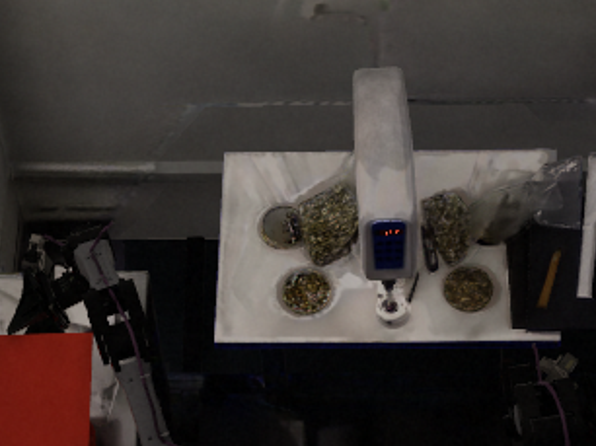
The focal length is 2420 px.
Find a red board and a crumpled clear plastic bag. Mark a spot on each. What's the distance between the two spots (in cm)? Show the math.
Red board: pixel (24, 437), depth ≈ 416.1 cm
Crumpled clear plastic bag: pixel (561, 189), depth ≈ 438.7 cm
Offset across the image ≈ 105.3 cm
Depth offset = 438.7 - 416.1 = 22.6 cm
Total distance = √(offset across the image² + depth offset²) = √(105.3² + 22.6²) = 107.7 cm
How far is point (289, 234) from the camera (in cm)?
441.8
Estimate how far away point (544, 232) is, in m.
4.368
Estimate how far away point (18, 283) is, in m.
4.502
